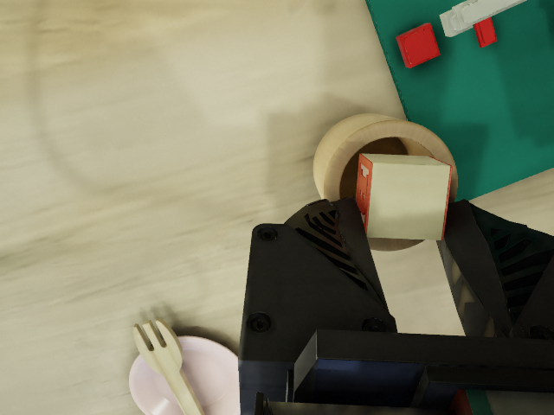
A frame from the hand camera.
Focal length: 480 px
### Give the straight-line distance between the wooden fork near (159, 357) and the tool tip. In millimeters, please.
182 mm.

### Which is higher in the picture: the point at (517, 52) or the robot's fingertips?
The point at (517, 52).

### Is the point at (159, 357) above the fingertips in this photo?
No.

